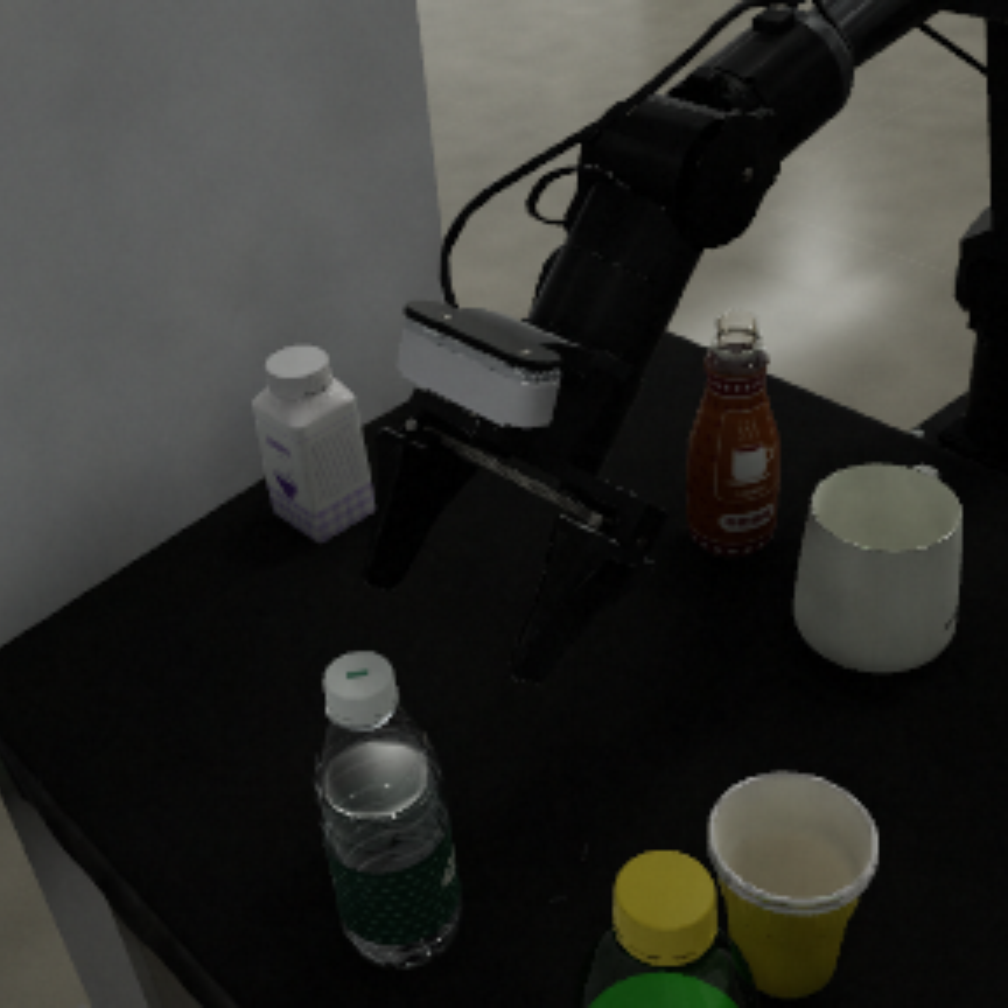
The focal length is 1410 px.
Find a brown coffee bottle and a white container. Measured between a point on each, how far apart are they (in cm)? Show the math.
Brown coffee bottle: pixel (747, 502), depth ≈ 87.7 cm
White container: pixel (313, 456), depth ≈ 92.9 cm
Gap across the image ≈ 27.6 cm
Depth gap = 92.9 - 87.7 = 5.2 cm
Total distance = √(gap across the image² + depth gap²) = √(27.6² + 5.2²) = 28.1 cm
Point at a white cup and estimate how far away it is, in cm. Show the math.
Position in the image: (876, 603)
Opposite edges: (878, 466), (878, 671)
Span in pixels = 671 - 466 = 205 px
Real span ≈ 12.0 cm
Distance = focal length · real span / span in pixels = 1410 · 12.0 / 205 = 82.5 cm
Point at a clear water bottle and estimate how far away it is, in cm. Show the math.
Position in the image: (390, 862)
Opposite edges: (325, 845), (451, 825)
Span in pixels = √((451 - 325)² + (845 - 825)²) = 128 px
Real span ≈ 5.8 cm
Distance = focal length · real span / span in pixels = 1410 · 5.8 / 128 = 63.9 cm
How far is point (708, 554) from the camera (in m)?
0.919
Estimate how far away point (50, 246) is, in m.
0.834
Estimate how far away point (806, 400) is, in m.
1.049
